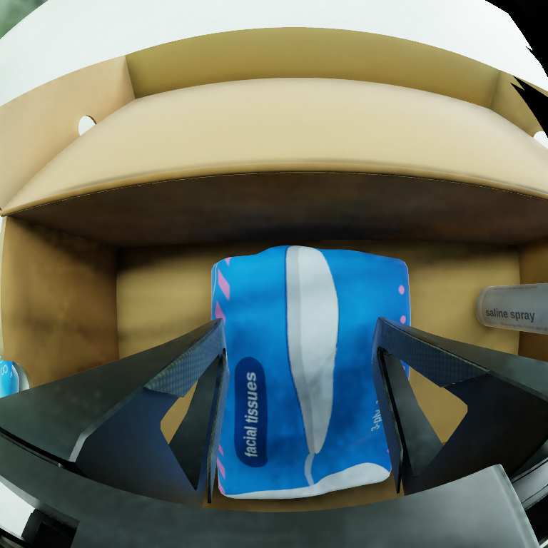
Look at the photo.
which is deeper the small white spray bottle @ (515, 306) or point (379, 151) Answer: small white spray bottle @ (515, 306)
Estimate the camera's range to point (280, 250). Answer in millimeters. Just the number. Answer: 116
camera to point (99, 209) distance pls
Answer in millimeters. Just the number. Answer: 81
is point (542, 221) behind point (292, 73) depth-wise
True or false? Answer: False
